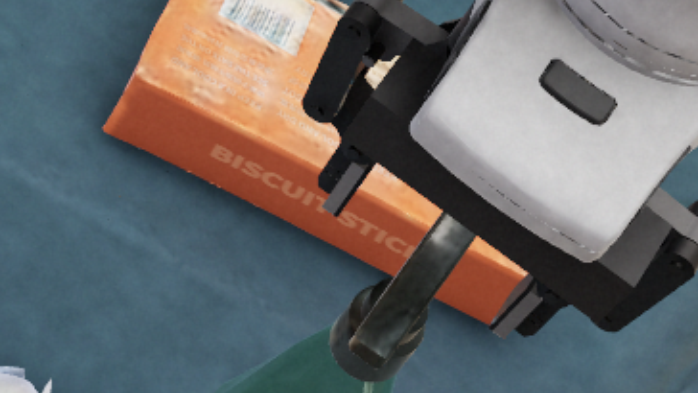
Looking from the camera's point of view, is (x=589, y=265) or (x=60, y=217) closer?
(x=589, y=265)

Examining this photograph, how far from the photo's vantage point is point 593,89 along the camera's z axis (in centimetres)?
70.0

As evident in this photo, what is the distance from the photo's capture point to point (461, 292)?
124.8 centimetres

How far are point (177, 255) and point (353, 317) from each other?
0.301 m

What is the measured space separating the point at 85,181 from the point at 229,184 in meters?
0.070

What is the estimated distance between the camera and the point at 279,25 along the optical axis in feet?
4.064

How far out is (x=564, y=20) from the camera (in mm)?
705

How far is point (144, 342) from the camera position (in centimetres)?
120.2

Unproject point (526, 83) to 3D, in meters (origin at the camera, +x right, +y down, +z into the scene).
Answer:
(0.048, -0.030, 0.699)

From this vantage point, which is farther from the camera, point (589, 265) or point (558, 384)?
point (558, 384)

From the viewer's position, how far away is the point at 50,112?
1.242 meters

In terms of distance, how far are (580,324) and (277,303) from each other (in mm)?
156

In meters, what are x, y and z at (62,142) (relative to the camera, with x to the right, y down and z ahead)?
(-0.137, -0.026, 1.236)

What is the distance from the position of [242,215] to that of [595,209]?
1.860 feet

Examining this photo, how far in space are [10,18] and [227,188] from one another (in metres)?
0.135

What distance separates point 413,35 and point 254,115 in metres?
0.407

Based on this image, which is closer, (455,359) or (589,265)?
(589,265)

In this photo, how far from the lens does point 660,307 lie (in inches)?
51.19

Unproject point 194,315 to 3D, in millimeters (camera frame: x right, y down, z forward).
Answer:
(-72, 56, 1216)

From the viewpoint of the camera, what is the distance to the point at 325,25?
1247 millimetres

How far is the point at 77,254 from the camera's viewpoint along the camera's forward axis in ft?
3.975
